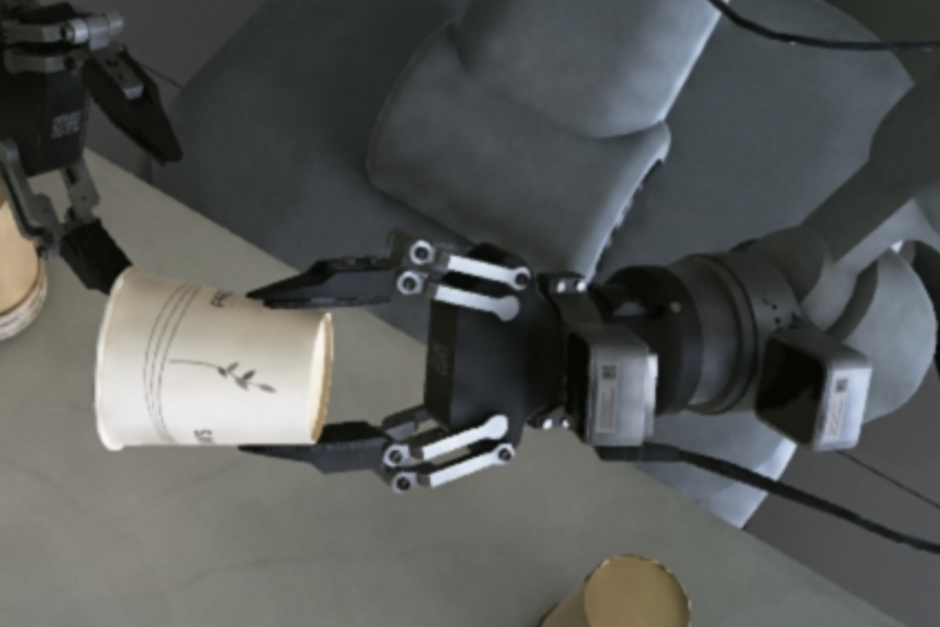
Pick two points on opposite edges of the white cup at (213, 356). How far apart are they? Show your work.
Actual size ≈ 6.1 cm
Opposite edges: (206, 443), (220, 289)
Apparent size = sqrt((220 - 206)^2 + (443 - 289)^2) = 155 px
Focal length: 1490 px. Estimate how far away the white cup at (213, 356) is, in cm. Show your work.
Distance = focal length * actual size / apparent size = 1490 * 6.1 / 155 = 58.6 cm
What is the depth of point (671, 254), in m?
1.158
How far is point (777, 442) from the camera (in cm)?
109.6
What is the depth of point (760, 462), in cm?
108.6
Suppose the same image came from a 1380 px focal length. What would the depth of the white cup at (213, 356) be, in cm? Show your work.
Distance = focal length * actual size / apparent size = 1380 * 6.1 / 155 = 54.3 cm
